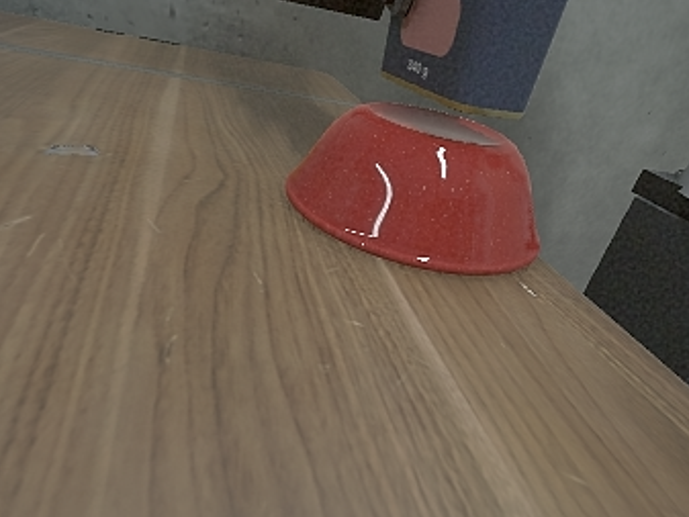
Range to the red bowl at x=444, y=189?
Approx. 23.6 centimetres.
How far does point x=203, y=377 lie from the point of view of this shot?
Approx. 14.5 centimetres.
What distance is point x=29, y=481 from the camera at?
Approx. 10.6 centimetres.
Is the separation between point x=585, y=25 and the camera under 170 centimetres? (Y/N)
Y.
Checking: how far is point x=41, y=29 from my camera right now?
Approx. 58.6 centimetres.
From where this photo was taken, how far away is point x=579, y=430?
Approx. 15.8 centimetres.
